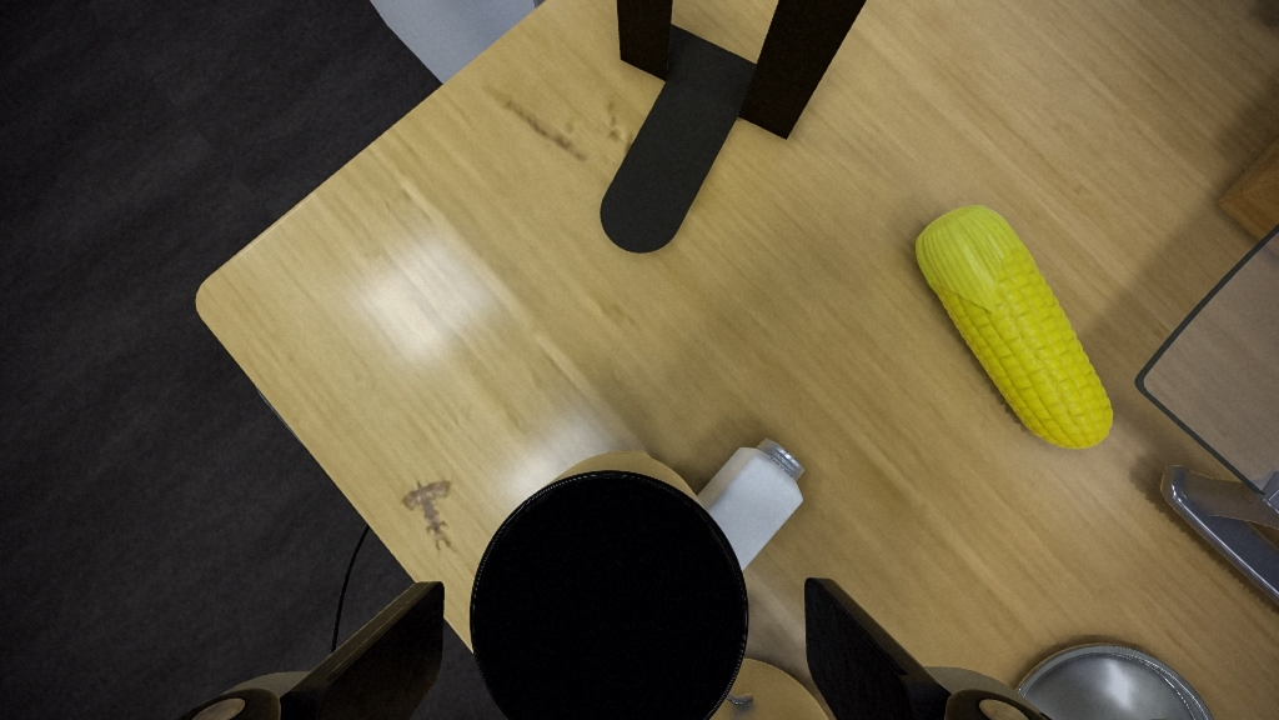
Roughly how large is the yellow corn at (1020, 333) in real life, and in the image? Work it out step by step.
True size ≈ 14.2 cm
Endpoints: (944, 213), (1093, 446)
Size in the image = sqrt((1093 - 944)^2 + (446 - 213)^2) = 277 px
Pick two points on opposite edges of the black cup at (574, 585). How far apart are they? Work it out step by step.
True size ≈ 7.5 cm
Endpoints: (473, 585), (745, 585)
Size in the image = 745 - 473 = 272 px
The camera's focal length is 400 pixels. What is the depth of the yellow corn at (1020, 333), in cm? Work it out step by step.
Depth = focal length * true size / size in the image = 400 * 14.2 / 277 = 20.5 cm
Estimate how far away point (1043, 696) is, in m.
0.223
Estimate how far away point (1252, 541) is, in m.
0.211
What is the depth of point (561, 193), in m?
0.252
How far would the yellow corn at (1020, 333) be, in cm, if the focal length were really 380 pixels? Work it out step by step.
Depth = focal length * true size / size in the image = 380 * 14.2 / 277 = 19.5 cm
